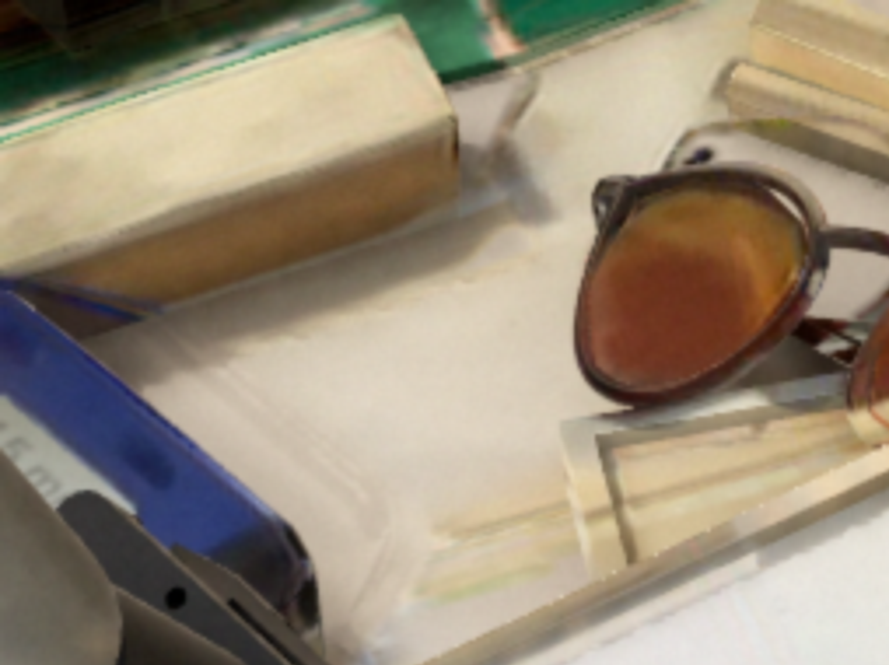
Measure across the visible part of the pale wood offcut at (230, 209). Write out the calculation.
True size ≈ 5.0 cm
Edge pixels: (189, 80), (255, 283)
Size in pixels = sqrt((255 - 189)^2 + (283 - 80)^2) = 213 px
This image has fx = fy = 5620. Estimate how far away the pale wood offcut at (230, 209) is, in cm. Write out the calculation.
Depth = focal length * true size / size in pixels = 5620 * 5.0 / 213 = 131.9 cm
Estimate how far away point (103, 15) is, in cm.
133.3
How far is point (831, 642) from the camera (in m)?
1.097
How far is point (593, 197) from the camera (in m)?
1.253
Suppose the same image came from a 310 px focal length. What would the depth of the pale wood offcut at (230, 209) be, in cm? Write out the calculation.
Depth = focal length * true size / size in pixels = 310 * 5.0 / 213 = 7.3 cm
